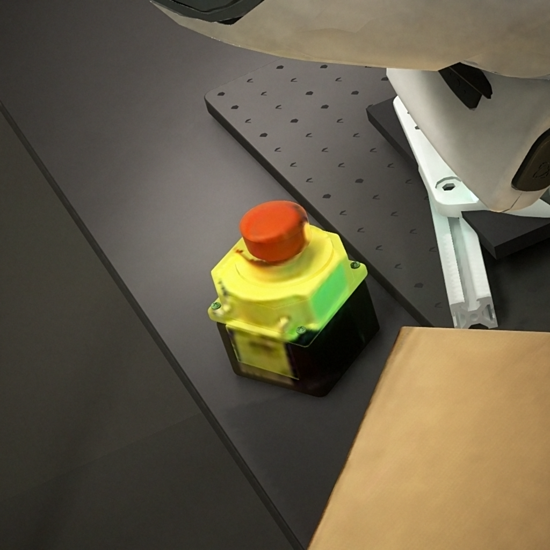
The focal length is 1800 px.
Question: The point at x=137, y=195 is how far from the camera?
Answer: 132.3 cm

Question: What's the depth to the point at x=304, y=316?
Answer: 106.2 cm

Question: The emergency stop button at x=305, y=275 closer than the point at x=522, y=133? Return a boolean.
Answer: false

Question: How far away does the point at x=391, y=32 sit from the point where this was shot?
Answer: 42.4 cm

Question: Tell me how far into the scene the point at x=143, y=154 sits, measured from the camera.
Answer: 136.8 cm

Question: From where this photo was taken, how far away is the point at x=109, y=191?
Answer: 133.7 cm

